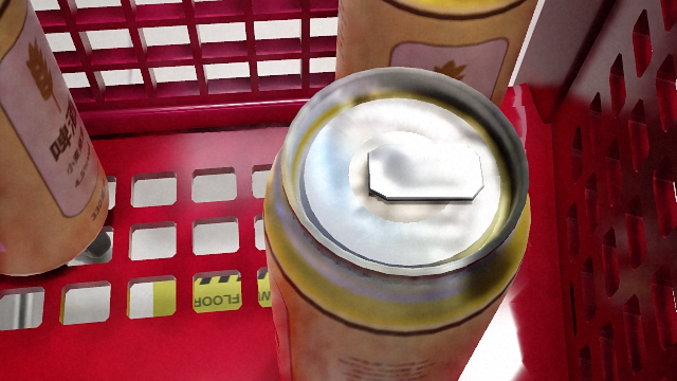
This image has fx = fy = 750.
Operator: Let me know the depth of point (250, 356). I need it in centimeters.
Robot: About 30.3 centimeters from the camera.
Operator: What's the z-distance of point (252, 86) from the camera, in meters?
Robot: 0.338 meters, roughly.
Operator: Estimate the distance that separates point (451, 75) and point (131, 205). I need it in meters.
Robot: Roughly 0.166 meters in a straight line.
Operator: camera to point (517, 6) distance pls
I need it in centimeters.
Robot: About 22.4 centimeters from the camera.
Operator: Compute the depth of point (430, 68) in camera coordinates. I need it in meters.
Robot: It's roughly 0.238 meters from the lens.
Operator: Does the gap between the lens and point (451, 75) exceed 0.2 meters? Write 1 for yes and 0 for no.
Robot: 1
